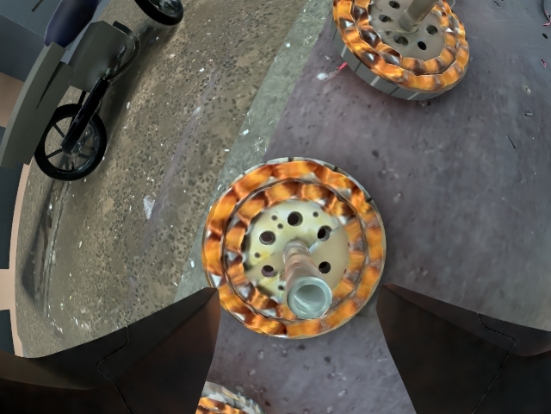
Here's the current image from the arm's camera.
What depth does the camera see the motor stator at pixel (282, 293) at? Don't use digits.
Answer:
One hundred sixty-three millimetres
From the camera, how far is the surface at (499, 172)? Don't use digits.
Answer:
One hundred fifty-two millimetres
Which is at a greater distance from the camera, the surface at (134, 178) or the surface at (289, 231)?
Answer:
The surface at (134, 178)
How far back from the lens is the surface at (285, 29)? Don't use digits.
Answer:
One thousand two hundred seventy-one millimetres
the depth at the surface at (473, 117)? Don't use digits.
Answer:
One hundred sixty-two millimetres
